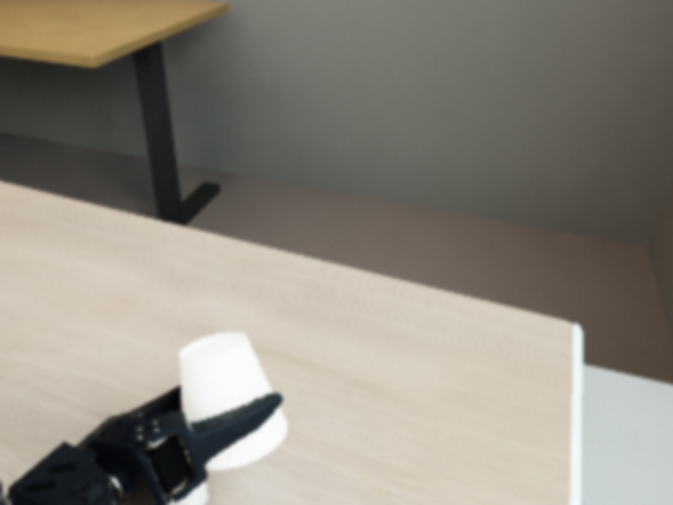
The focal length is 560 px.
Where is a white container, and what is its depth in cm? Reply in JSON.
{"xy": [205, 366], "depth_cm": 35.5}
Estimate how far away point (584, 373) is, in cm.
79.0
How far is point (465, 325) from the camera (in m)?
0.567
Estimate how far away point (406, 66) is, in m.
1.992
